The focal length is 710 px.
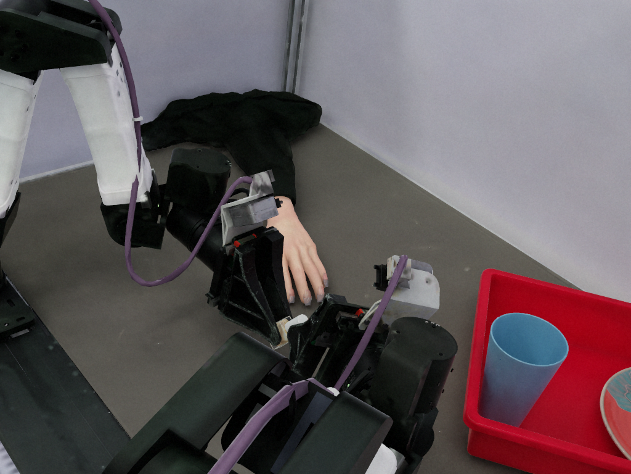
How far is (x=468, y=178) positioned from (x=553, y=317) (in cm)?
37.4

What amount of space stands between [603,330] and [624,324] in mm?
29

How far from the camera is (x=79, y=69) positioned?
29.22 inches

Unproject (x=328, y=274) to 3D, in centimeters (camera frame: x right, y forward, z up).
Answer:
(2.0, 108.5, -5.8)

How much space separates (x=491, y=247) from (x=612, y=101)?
0.30 metres

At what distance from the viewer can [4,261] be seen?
1015 mm

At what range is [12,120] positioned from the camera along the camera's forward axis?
0.78 meters

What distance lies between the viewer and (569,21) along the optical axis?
41.96 inches

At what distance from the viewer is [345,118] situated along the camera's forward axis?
59.41 inches

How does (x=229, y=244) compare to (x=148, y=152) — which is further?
(x=148, y=152)

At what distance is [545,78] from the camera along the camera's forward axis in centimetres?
112.5

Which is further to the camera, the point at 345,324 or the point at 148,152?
the point at 148,152

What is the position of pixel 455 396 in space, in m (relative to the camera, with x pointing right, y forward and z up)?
(0.179, 0.915, -0.204)

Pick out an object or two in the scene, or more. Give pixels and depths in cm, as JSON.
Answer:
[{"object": "blue cup", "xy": [538, 351], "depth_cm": 86.2}, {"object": "black sleeve", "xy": [288, 115], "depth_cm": 138.3}]

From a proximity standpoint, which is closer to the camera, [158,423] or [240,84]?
[158,423]

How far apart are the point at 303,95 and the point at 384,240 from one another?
21.29 inches

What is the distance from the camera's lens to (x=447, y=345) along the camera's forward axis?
22.67 inches

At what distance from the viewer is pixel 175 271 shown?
32.40 inches
